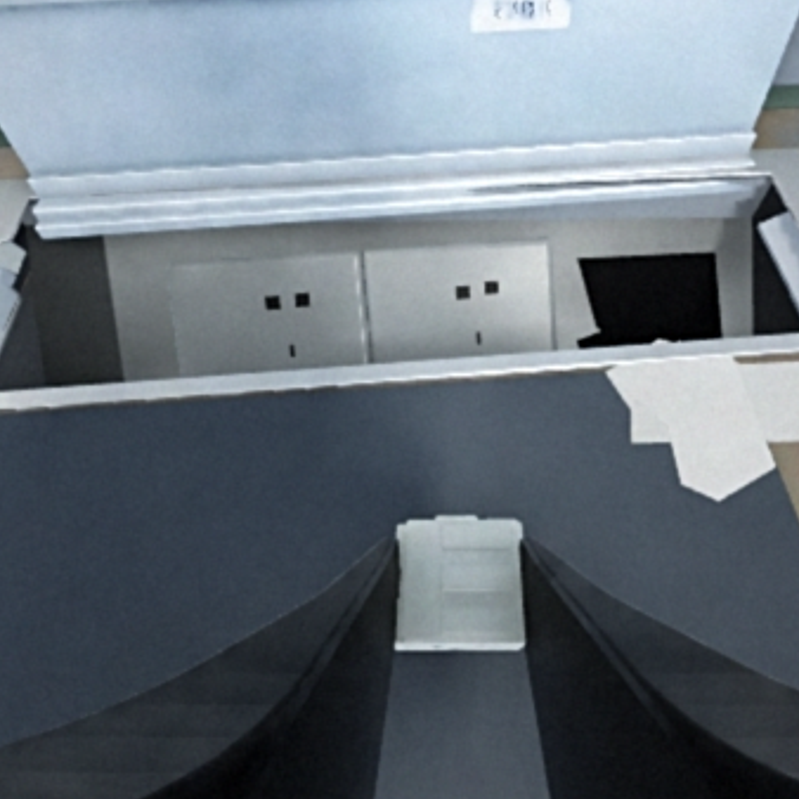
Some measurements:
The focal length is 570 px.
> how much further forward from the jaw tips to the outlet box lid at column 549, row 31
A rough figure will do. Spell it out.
seventeen centimetres
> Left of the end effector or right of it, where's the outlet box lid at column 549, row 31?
right
